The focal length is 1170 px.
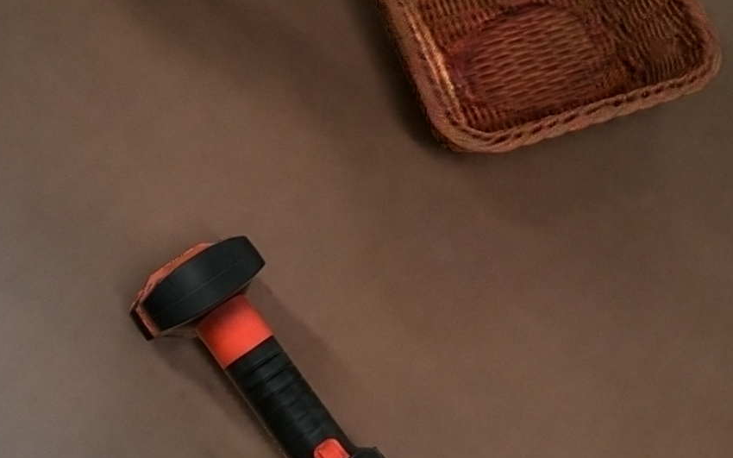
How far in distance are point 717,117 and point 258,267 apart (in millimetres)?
347

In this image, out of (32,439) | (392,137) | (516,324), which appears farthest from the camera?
(392,137)

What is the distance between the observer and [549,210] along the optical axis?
74.7 cm

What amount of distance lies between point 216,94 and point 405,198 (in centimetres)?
14.4

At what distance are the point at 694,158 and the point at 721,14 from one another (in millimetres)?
121

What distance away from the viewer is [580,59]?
79.3cm

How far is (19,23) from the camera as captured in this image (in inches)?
30.83

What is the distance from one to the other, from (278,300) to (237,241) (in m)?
0.092

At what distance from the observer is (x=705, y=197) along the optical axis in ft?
2.488

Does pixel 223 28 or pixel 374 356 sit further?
pixel 223 28

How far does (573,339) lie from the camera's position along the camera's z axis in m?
0.712

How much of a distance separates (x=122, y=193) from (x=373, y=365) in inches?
7.57

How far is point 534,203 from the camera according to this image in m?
0.749

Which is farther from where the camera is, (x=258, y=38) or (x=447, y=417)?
(x=258, y=38)

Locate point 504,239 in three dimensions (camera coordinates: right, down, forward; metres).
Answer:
(0.087, 0.006, 0.737)

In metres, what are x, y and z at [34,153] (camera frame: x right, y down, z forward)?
(-0.211, -0.048, 0.743)

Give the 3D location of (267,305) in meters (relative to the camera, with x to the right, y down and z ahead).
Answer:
(-0.060, 0.046, 0.709)

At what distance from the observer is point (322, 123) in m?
0.764

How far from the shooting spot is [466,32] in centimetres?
79.7

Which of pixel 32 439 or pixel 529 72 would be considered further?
pixel 529 72

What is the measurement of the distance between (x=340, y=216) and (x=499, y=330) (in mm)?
122

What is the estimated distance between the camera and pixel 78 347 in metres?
0.691

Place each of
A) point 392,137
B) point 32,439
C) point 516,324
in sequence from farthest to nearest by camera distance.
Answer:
point 392,137 → point 516,324 → point 32,439
